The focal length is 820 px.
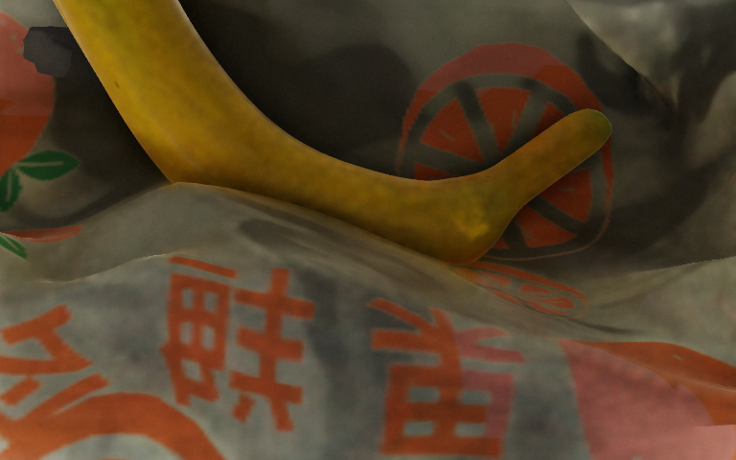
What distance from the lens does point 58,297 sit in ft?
0.428

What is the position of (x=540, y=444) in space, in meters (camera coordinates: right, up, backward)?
(0.024, -0.030, -0.116)

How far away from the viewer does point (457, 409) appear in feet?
0.380

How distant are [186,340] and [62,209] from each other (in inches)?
2.90

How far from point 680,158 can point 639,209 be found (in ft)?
0.054

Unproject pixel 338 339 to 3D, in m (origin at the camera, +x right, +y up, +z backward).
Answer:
(-0.004, -0.016, -0.120)

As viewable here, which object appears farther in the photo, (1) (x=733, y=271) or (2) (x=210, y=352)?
(1) (x=733, y=271)

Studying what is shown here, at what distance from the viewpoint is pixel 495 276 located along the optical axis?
0.186 metres

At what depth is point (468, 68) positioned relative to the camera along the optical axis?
0.691ft

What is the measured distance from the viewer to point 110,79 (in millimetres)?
169

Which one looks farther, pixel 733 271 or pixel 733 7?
pixel 733 7

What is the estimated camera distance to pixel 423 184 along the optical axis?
0.188 meters

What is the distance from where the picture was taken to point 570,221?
0.697ft

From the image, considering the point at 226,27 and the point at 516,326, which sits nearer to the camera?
the point at 516,326

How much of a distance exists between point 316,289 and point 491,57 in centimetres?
10.9

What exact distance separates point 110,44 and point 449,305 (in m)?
0.089

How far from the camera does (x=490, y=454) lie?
117 mm
